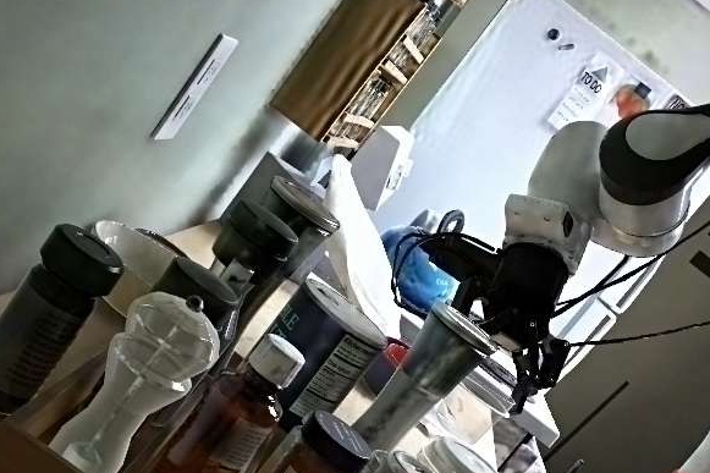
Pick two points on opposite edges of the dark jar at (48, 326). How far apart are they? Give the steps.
Actual span ≈ 4.5 cm
Edge pixels: (9, 300), (71, 342)
Apparent span = √((71 - 9)² + (342 - 300)²) = 75 px
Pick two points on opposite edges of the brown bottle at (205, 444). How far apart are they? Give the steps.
Actual span ≈ 4.5 cm
Edge pixels: (181, 427), (240, 470)
Apparent span = √((240 - 181)² + (470 - 427)²) = 73 px
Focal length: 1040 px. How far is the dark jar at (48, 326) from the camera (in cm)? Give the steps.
Depth = focal length · actual span / apparent span = 1040 · 4.5 / 75 = 62.4 cm
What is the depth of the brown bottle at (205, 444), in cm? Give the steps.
Depth = focal length · actual span / apparent span = 1040 · 4.5 / 73 = 64.1 cm
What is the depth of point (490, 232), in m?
2.850
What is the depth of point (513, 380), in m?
2.093
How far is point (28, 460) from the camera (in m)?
0.551
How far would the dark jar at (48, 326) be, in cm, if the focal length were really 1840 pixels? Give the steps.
Depth = focal length · actual span / apparent span = 1840 · 4.5 / 75 = 110.4 cm
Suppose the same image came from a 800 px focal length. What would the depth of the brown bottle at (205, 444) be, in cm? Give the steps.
Depth = focal length · actual span / apparent span = 800 · 4.5 / 73 = 49.3 cm
